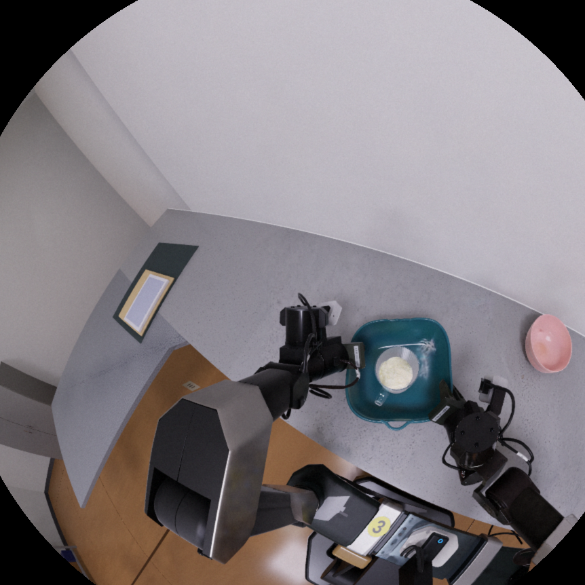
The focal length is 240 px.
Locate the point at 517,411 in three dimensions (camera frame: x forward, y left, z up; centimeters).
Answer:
(32.9, -52.2, -27.0)

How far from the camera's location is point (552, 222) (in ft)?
0.81

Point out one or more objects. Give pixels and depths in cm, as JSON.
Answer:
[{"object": "pink bowl", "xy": [547, 332], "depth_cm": 36.1}, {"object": "clear cup", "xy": [382, 357], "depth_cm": 41.6}, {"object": "dark mat", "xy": [170, 259], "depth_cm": 111.1}, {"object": "tan rectangular slab", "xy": [124, 311], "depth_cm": 104.0}]

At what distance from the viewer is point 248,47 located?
31.4cm

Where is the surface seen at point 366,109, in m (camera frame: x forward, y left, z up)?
(0.348, -0.134, 0.349)

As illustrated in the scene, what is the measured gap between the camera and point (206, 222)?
116.8 cm

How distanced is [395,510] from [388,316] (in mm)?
483

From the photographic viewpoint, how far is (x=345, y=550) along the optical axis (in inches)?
12.19

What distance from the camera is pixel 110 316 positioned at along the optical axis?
3.643 feet

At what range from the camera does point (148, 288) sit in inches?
40.05

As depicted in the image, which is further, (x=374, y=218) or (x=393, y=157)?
(x=374, y=218)

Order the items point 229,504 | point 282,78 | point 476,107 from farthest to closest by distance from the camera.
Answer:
point 282,78 > point 476,107 > point 229,504

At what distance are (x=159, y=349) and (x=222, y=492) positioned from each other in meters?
0.85

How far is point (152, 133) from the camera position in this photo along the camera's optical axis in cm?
76.9

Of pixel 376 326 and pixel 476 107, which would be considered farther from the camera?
pixel 376 326

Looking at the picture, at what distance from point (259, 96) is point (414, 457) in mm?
893

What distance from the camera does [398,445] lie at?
41.4 centimetres

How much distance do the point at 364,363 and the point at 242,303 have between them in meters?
0.49
